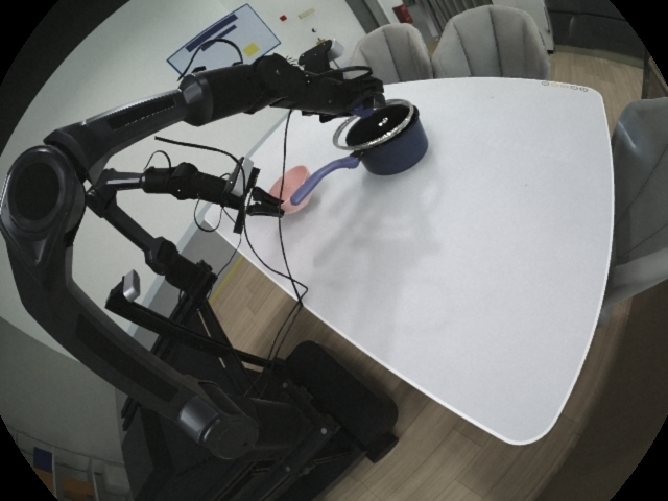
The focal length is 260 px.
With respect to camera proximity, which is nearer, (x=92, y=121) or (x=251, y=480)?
(x=92, y=121)

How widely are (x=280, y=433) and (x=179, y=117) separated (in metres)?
0.374

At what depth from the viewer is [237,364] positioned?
1.705ft

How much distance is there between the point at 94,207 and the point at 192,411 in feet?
1.814

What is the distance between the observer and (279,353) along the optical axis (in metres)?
1.379

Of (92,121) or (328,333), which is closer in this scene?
(92,121)

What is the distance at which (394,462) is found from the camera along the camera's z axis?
2.508 feet

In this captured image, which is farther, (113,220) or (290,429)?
(113,220)

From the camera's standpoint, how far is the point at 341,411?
2.716ft

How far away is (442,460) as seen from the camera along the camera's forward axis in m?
0.680

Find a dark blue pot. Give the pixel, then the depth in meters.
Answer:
(391, 160), 0.460 meters

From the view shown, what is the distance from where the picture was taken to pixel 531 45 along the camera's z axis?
0.443 metres

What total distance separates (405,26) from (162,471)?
1719mm

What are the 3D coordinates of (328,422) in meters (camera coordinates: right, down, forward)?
(-0.008, 0.252, 0.319)

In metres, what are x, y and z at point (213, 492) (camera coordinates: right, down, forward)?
(-0.246, 0.492, 0.314)

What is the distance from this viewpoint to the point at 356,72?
1043 mm

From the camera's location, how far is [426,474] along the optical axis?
0.674 meters

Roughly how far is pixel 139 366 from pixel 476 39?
121.0cm
